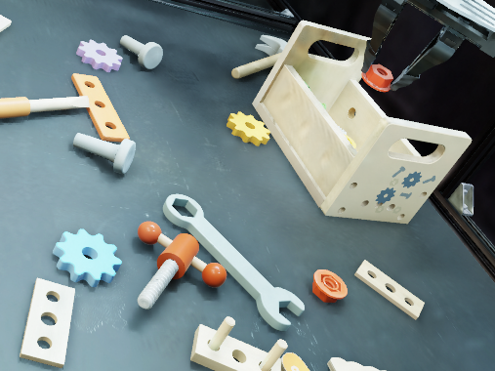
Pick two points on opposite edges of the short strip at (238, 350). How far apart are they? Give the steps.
Real span ≈ 7.2 cm
Endpoints: (195, 332), (281, 369)
Span in pixels = √((281 - 195)² + (369 - 332)²) = 94 px
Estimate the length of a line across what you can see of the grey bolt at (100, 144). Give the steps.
Real span ≈ 5.9 cm
Endpoints: (77, 133), (132, 160)
Span in pixels = √((132 - 77)² + (160 - 133)²) = 61 px
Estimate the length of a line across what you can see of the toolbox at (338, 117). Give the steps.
Real span ≈ 24.0 cm
Endpoints: (278, 57), (424, 202)
Span in pixels = √((424 - 278)² + (202 - 57)²) = 206 px
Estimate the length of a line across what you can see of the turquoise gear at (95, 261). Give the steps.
Real span ≈ 5.2 cm
Endpoints: (58, 242), (116, 273)
Span in pixels = √((116 - 58)² + (273 - 242)²) = 66 px
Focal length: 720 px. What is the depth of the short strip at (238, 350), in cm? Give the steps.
Depth = focal length × real span / span in pixels = 720 × 7.2 / 94 = 55.1 cm
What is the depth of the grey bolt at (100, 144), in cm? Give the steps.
Depth = focal length × real span / span in pixels = 720 × 5.9 / 61 = 69.6 cm
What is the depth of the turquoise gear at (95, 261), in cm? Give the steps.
Depth = focal length × real span / span in pixels = 720 × 5.2 / 66 = 56.7 cm
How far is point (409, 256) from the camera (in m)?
0.782
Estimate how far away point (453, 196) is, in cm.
88.1
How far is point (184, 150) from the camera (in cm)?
76.6
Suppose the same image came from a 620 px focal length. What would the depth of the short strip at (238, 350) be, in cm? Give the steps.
Depth = focal length × real span / span in pixels = 620 × 7.2 / 94 = 47.5 cm
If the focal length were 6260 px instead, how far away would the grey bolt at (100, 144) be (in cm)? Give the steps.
Depth = focal length × real span / span in pixels = 6260 × 5.9 / 61 = 605.5 cm
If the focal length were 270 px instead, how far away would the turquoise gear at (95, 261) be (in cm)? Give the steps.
Depth = focal length × real span / span in pixels = 270 × 5.2 / 66 = 21.3 cm
